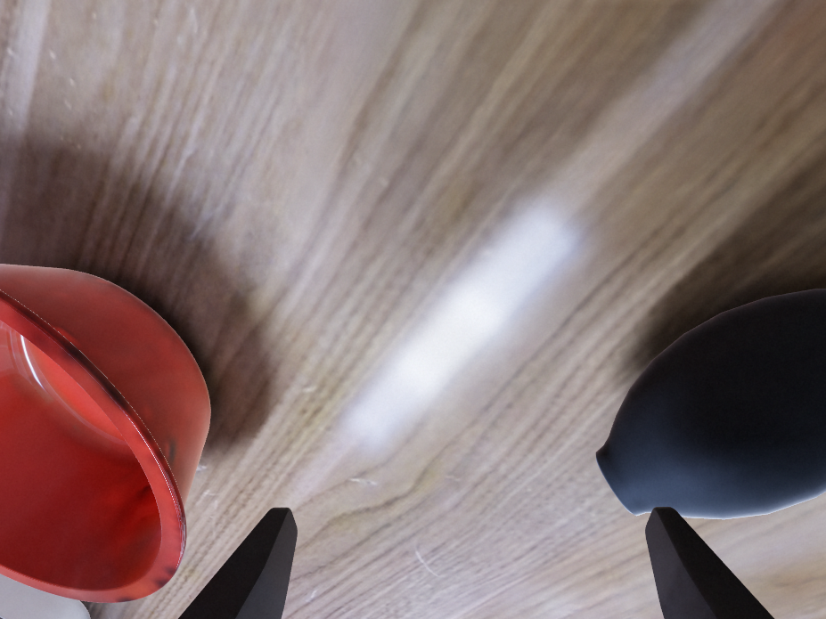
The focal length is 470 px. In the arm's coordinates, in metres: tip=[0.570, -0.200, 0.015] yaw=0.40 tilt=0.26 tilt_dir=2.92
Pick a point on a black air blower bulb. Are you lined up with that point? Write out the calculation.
Black air blower bulb: pixel (801, 376)
Spot straight below the gripper: (510, 351)
Offset right in the image ≈ 0.072 m
Offset up in the image ≈ 0.027 m (measured in the arm's xy plane; from this camera angle, the point appears below the landing spot)
Image right, in the arm's axes = (cos(yaw), sin(yaw)) = (cos(0.40), sin(0.40)) = (0.921, 0.389)
Image up, in the arm's axes = (-sin(yaw), cos(yaw)) = (-0.389, 0.921)
Move = offset right × image right + offset up × image up = 0.072 × (0.921, 0.389) + 0.027 × (-0.389, 0.921) = (0.056, 0.053) m
Goal = tip + move = (0.570, -0.200) + (0.056, 0.053) = (0.626, -0.147) m
Distance to move = √(0.056² + 0.053²) = 0.077 m
Lined up (within 0.02 m)? 0.077 ≥ 0.02, so no
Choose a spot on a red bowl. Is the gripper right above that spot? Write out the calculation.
Red bowl: pixel (71, 455)
Spot straight below the gripper: (510, 351)
Offset right in the image ≈ -0.214 m
Offset up in the image ≈ -0.077 m
Image right, in the arm's axes = (cos(yaw), sin(yaw)) = (cos(0.40), sin(0.40)) = (0.921, 0.389)
Image up, in the arm's axes = (-sin(yaw), cos(yaw)) = (-0.389, 0.921)
Move = offset right × image right + offset up × image up = -0.214 × (0.921, 0.389) + (-0.077) × (-0.389, 0.921) = (-0.167, -0.154) m
Goal = tip + move = (0.570, -0.200) + (-0.167, -0.154) = (0.403, -0.354) m
Distance to move = √((-0.167)² + (-0.154)²) = 0.227 m
Lined up (within 0.02 m)? 0.227 ≥ 0.02, so no
